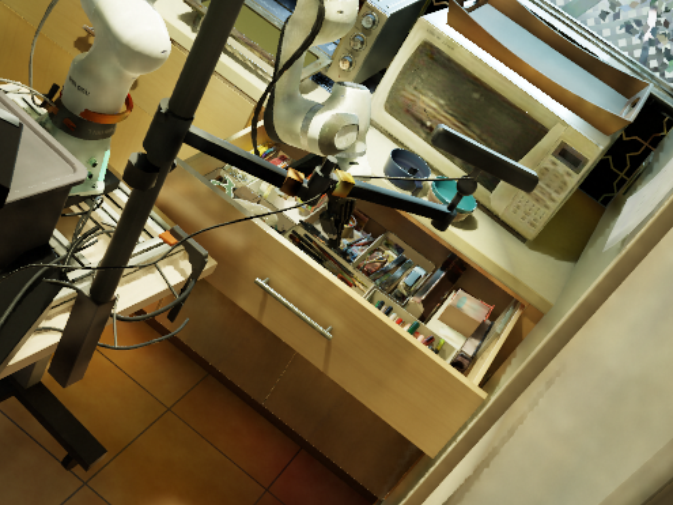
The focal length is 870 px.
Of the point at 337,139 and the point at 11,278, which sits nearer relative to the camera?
the point at 11,278

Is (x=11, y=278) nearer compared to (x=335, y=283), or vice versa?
(x=11, y=278)

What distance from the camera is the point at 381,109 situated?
2.15m

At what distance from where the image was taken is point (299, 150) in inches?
89.03

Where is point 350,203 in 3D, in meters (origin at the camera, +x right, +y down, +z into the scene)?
(0.029, -0.105, 1.880)

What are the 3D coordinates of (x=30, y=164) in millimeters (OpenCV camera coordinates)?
(-500, -144, 1421)

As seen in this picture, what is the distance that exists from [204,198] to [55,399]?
2.464 ft

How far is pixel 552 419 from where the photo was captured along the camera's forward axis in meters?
1.15

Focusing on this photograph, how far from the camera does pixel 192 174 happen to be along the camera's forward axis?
1777mm

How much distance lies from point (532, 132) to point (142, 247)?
920 millimetres

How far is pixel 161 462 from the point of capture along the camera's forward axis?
7.601 ft

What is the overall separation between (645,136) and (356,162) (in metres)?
1.01

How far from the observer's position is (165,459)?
232.9 cm

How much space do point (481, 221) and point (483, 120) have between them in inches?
9.42

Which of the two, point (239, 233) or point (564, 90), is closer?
point (239, 233)

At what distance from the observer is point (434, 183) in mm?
2038

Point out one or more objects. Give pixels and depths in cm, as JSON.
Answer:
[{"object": "tray", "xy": [593, 86], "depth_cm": 220.6}, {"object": "open wooden drawer", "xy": [272, 283], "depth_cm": 179.5}]

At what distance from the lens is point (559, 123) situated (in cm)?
195.6
